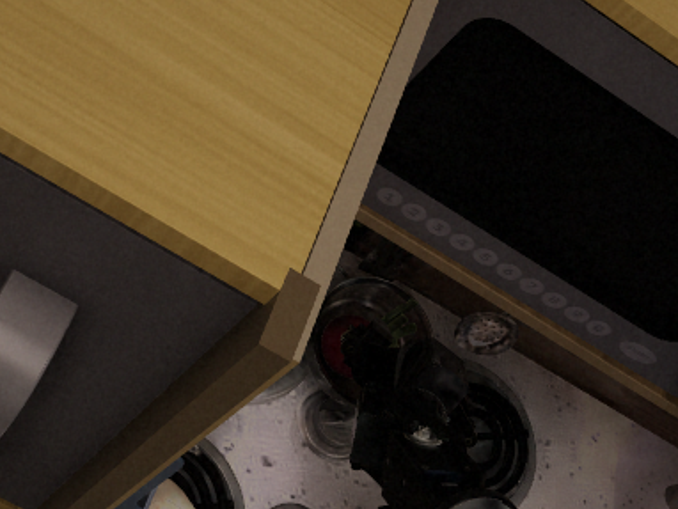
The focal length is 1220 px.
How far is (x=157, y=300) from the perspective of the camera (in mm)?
395

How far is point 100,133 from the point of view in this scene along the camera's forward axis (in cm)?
36.2

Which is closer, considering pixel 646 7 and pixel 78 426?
pixel 78 426

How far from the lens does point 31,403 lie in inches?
19.05

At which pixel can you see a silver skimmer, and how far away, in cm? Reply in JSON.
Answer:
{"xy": [462, 330], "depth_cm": 90.0}

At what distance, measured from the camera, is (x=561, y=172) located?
0.618m

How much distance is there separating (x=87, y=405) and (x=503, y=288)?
0.296m

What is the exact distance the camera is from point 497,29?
0.558m

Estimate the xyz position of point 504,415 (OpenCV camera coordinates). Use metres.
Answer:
(0.129, 0.126, 0.949)

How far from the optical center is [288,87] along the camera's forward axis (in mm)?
405

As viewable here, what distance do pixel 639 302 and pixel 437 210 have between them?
12.6 centimetres

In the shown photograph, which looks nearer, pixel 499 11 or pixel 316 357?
pixel 499 11

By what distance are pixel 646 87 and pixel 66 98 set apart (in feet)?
0.948

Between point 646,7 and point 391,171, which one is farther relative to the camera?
point 391,171

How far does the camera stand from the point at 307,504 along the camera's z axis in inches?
33.71

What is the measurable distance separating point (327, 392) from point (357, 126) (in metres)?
0.492

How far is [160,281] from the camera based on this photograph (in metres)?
0.385

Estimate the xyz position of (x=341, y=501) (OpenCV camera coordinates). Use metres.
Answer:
(0.002, 0.176, 0.870)
